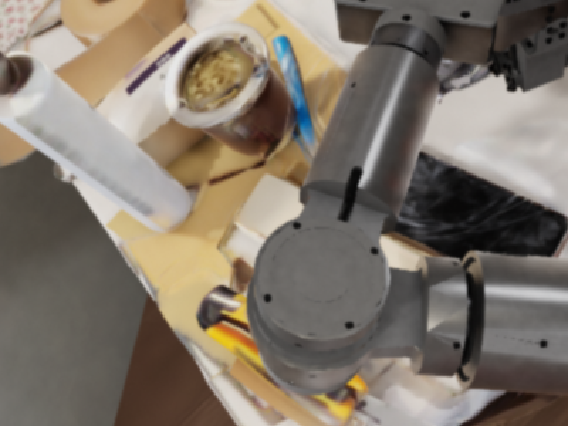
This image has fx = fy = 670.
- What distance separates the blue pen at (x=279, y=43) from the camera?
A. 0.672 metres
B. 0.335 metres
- A. 0.672 metres
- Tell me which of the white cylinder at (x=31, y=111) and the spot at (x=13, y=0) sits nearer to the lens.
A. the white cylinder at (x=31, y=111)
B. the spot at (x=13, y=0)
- A. the white cylinder at (x=31, y=111)
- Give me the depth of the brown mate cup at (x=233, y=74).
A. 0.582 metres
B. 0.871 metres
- A. 0.582 metres
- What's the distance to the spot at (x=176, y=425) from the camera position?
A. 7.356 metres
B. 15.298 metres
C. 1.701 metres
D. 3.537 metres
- C. 1.701 metres
